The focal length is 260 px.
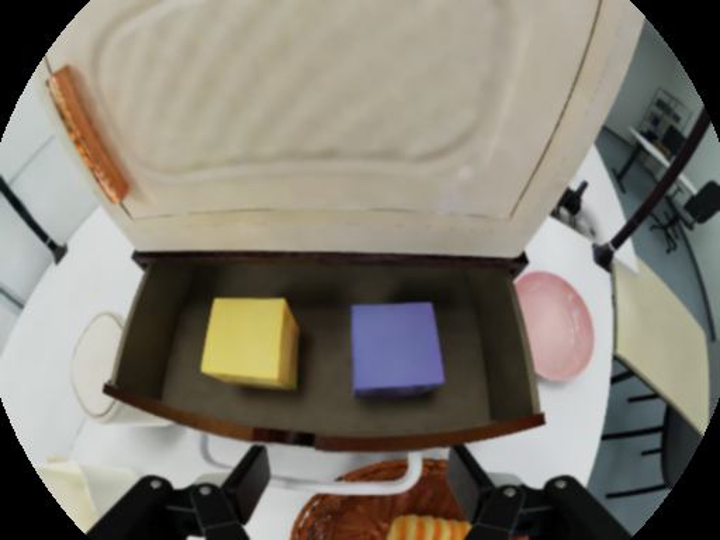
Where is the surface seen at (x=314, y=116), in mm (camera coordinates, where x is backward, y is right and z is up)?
(-97, -19, 65)

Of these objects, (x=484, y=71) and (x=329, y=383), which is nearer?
(x=484, y=71)

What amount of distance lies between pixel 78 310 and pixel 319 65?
0.72 m

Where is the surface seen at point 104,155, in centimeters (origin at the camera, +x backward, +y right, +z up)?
(-9.0, -14.7, 6.6)

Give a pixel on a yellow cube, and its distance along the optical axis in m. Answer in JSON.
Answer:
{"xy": [265, 350], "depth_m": 0.163}

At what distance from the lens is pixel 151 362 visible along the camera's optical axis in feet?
0.60

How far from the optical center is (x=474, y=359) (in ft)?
0.73

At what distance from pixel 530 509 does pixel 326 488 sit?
130mm

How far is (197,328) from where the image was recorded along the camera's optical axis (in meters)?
0.23

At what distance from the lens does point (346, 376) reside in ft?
0.71

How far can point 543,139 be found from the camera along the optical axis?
0.313ft

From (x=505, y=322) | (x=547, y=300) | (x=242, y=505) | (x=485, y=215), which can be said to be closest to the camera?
(x=242, y=505)

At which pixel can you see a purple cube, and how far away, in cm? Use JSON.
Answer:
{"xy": [388, 353], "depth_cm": 16.5}

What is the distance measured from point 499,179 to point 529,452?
1.246ft

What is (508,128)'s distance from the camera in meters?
0.10

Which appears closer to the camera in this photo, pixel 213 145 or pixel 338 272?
pixel 213 145

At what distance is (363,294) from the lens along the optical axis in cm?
26.0

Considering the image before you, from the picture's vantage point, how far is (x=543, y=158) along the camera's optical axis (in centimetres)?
10.4

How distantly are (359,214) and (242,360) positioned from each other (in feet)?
0.40
